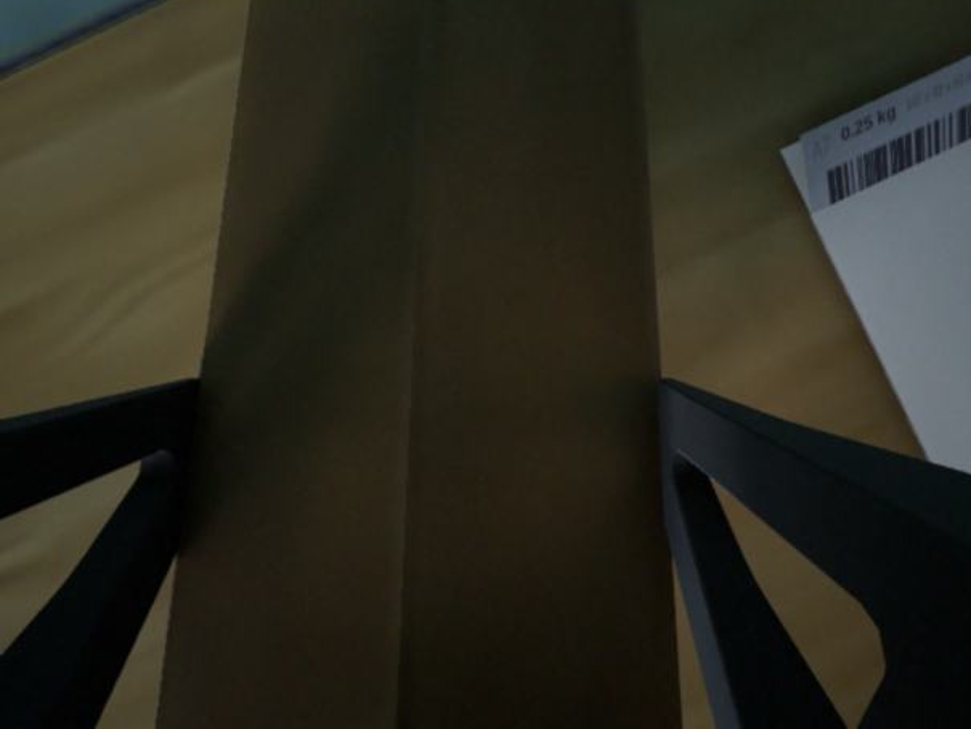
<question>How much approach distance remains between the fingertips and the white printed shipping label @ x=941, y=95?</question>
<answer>3.7 inches</answer>
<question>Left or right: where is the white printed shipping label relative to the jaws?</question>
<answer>right</answer>
